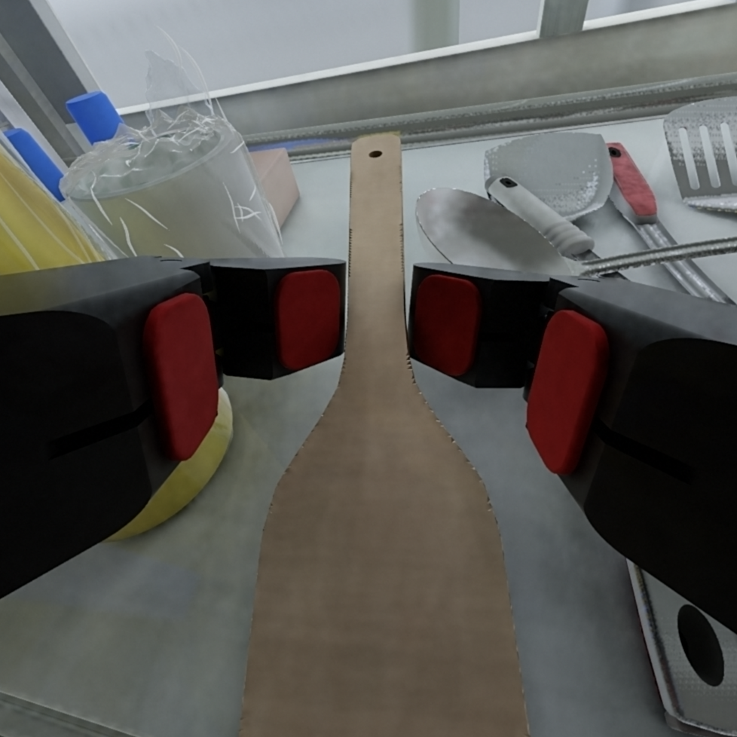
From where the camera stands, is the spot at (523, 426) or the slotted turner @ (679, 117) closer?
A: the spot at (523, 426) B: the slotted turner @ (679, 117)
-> A
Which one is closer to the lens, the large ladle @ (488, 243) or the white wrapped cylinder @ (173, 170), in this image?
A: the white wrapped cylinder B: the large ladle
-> A
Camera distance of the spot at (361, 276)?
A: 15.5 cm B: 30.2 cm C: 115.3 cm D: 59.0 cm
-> A
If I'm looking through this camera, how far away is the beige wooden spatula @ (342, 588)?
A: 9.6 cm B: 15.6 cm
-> A
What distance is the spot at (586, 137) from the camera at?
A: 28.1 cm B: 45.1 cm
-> A
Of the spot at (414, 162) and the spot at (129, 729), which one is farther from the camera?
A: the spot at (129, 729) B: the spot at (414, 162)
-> B
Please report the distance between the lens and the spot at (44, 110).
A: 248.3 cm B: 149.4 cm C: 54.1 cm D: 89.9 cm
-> C
